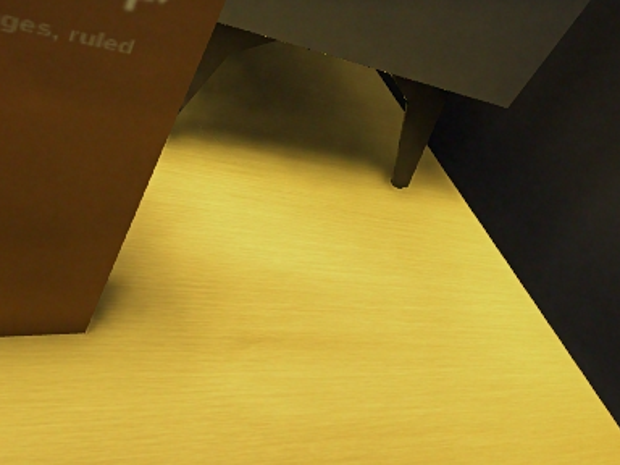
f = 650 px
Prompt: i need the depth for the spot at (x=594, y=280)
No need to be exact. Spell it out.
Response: Seventy-four centimetres.

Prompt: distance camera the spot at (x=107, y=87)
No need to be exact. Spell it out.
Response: Twenty-four centimetres.

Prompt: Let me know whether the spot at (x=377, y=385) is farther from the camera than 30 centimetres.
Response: Yes.

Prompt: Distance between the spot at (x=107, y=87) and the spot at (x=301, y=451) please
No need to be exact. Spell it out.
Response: Twenty-one centimetres.

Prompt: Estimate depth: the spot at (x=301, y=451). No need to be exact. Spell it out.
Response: Thirty-five centimetres.

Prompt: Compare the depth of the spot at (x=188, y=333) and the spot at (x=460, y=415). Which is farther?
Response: The spot at (x=460, y=415).

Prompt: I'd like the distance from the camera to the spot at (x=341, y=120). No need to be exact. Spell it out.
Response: Sixty-seven centimetres.

